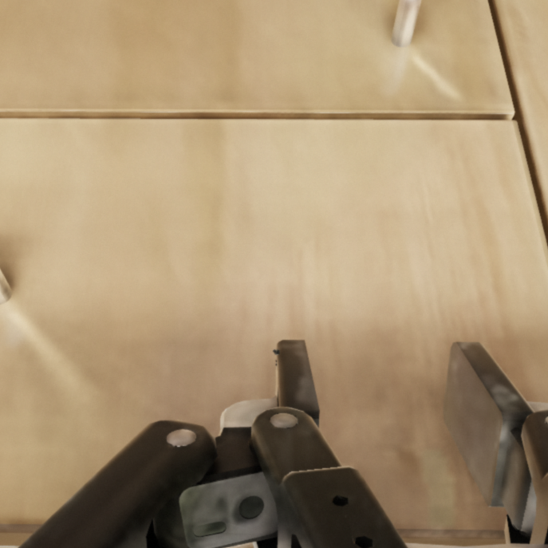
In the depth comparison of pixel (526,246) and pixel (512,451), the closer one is pixel (512,451).
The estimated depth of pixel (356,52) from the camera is 28 centimetres.
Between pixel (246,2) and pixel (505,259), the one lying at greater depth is pixel (246,2).
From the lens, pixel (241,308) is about 22 centimetres away.
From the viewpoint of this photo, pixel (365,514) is 9 centimetres away.
